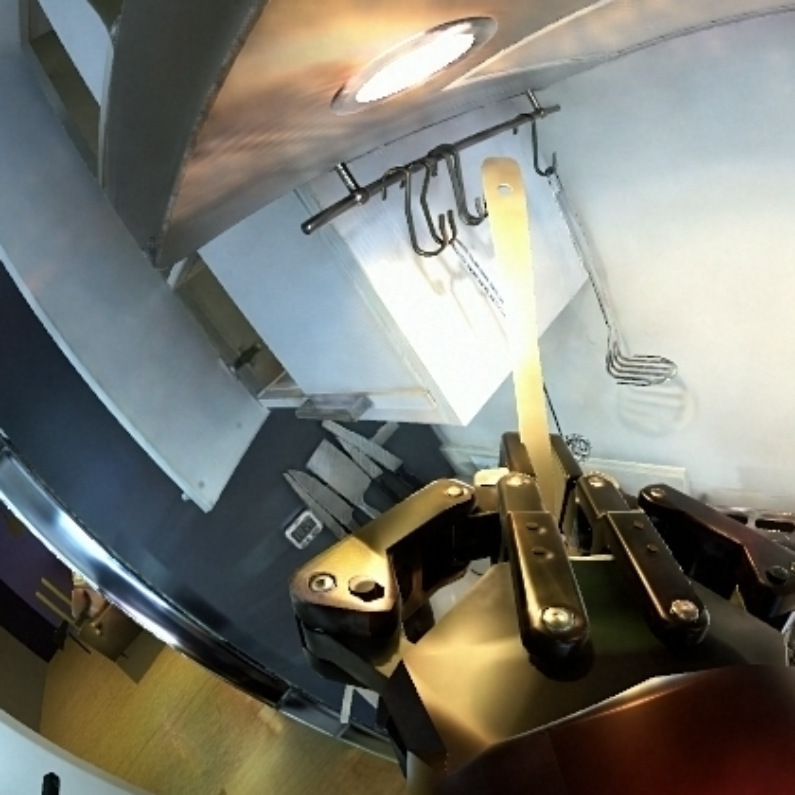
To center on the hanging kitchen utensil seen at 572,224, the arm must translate right.
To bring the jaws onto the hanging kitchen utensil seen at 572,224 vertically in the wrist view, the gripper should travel 0.12 meters up.
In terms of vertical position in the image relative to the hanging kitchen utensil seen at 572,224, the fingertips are further down.
